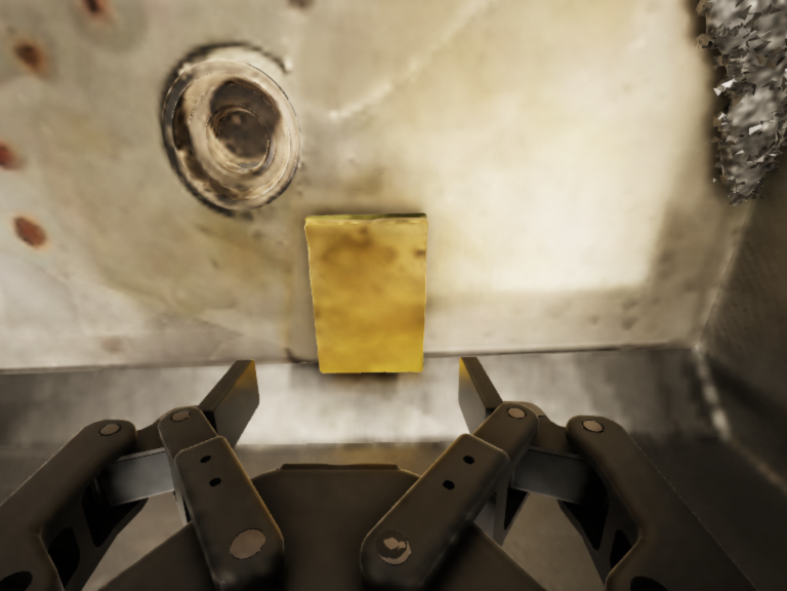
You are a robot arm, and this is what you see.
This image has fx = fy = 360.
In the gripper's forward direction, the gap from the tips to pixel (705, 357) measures 3.2 inches.
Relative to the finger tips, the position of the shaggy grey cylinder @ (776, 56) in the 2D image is higher.
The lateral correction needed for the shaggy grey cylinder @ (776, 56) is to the right.
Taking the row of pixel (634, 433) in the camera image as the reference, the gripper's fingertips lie above it.
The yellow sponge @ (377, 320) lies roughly 2.6 inches from the fingertips.
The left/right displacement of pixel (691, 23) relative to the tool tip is 6.2 inches to the right.
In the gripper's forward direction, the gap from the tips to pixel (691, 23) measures 2.5 inches.
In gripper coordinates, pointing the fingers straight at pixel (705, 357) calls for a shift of 9.0 inches to the right and 1.3 inches down.
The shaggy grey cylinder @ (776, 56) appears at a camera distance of 6.4 inches.
